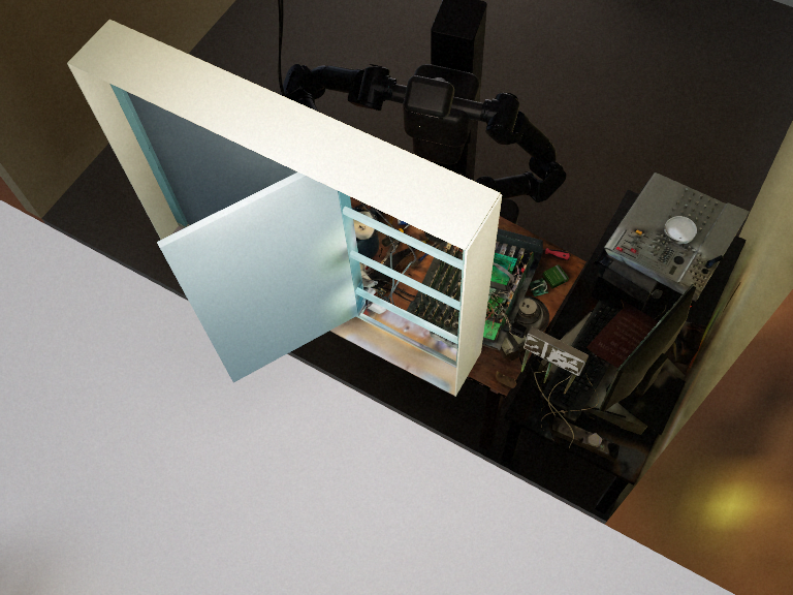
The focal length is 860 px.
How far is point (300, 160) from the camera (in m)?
2.047
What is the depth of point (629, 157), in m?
4.352
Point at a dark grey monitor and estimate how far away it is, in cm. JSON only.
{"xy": [642, 400], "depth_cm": 307.4}
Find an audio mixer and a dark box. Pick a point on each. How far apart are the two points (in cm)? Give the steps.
Audio mixer: pixel (682, 263), depth ≈ 307.1 cm
Dark box: pixel (610, 283), depth ≈ 322.0 cm
Gap across the image ≈ 22.8 cm
Depth gap = 322.0 - 307.1 = 14.9 cm
Total distance = √(gap across the image² + depth gap²) = √(22.8² + 14.9²) = 27.2 cm
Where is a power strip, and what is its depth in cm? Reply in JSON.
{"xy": [606, 449], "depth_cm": 304.0}
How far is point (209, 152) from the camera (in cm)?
245.5
